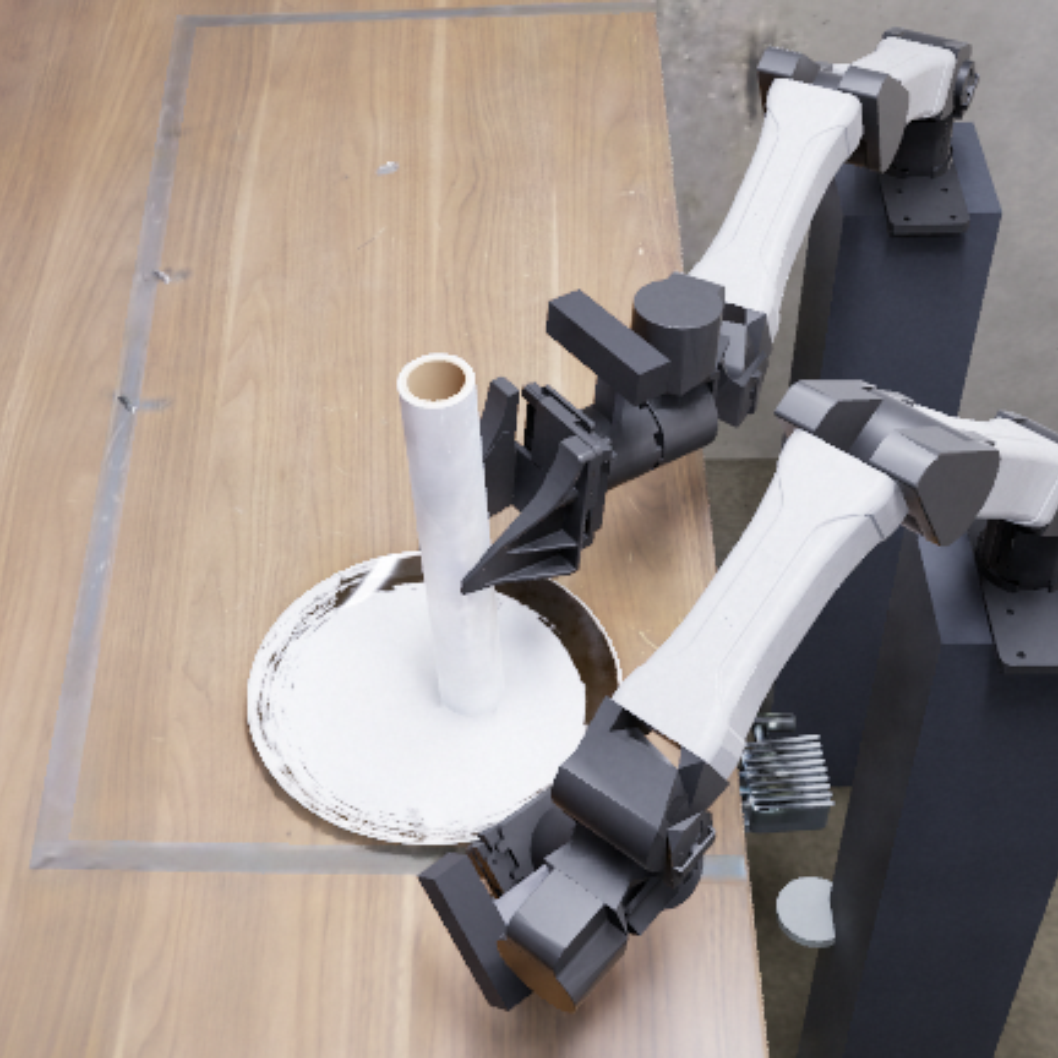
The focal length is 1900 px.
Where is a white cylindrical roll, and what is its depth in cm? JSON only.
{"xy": [454, 415], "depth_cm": 110.8}
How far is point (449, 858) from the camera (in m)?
1.11
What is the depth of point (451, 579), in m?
1.22
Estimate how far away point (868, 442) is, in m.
1.07
